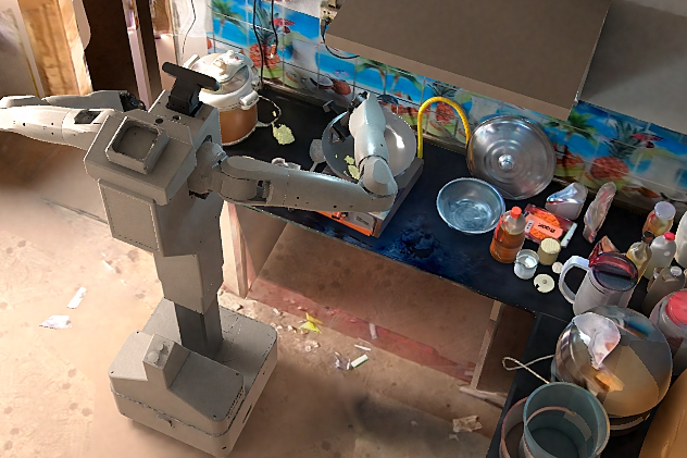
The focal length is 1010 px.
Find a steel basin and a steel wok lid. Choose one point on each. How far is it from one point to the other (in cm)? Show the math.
Steel basin: pixel (482, 212), depth: about 371.1 cm
Steel wok lid: pixel (498, 155), depth: about 365.6 cm
Offset across the image: about 21.9 cm
Depth offset = 371.1 - 365.6 = 5.5 cm
Straight-line distance = sqrt(offset across the image^2 + depth offset^2) = sqrt(21.9^2 + 5.5^2) = 22.6 cm
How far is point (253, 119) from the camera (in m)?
3.882
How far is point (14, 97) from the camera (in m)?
3.269
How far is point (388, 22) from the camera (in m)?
3.007
